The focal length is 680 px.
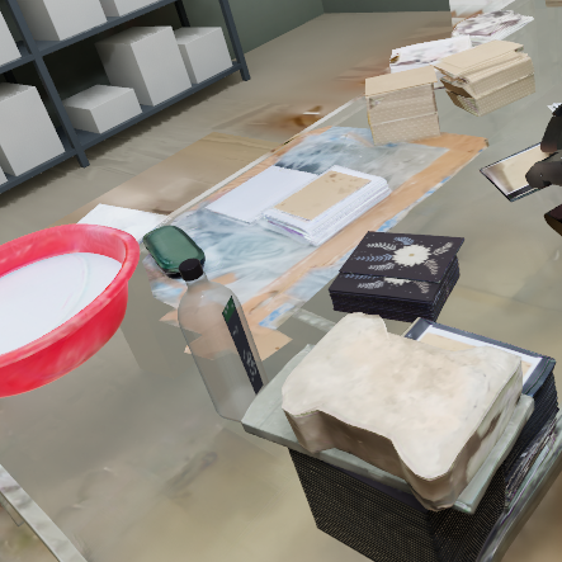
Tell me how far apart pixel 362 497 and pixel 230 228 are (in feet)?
2.782

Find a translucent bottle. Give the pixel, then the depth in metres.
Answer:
(220, 359), 0.879 metres

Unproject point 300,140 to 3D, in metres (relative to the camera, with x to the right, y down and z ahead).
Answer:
(0.049, -0.361, 1.726)

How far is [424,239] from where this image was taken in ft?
3.640

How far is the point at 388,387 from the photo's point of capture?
0.623 m

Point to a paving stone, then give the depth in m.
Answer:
(357, 402), 0.621 m

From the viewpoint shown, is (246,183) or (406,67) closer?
(246,183)

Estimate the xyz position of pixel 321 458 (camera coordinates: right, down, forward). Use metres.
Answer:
(0.040, 0.172, 0.671)

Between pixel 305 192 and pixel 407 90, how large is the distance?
0.357 metres

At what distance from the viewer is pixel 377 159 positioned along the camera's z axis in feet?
4.984

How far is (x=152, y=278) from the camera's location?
134.2cm

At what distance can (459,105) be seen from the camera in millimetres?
1630

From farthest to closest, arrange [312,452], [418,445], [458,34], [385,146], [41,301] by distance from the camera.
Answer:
[458,34] > [385,146] > [41,301] > [312,452] > [418,445]

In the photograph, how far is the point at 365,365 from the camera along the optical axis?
0.654 m

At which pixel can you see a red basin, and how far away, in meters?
[28,308], 1.248 meters

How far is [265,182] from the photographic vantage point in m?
1.555

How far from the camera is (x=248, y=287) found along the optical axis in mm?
1227

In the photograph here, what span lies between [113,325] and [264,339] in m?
0.280

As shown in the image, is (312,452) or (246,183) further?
(246,183)

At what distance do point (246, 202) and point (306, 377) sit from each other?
87.6 cm
